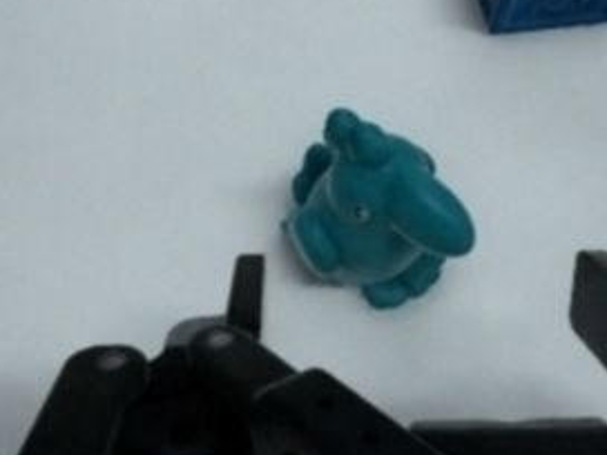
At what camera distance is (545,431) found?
9.7 cm

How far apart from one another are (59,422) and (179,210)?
0.526 ft

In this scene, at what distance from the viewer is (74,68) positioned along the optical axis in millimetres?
278

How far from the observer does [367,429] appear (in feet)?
0.287

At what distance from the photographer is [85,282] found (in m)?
0.241

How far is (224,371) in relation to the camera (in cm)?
10.7

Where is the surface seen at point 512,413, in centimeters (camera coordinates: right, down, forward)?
(6.9, 6.1, 22.2)

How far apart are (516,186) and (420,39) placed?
0.259ft

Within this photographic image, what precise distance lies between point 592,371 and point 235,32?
19.6cm

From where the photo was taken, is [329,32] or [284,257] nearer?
[284,257]

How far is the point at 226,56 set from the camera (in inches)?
10.97

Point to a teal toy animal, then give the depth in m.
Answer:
(407,228), 0.185 m

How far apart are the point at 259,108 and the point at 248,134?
14mm

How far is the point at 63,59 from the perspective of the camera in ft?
0.918

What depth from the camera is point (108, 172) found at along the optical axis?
258 millimetres

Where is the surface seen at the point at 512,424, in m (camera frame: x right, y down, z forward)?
(0.031, 0.029, 0.100)
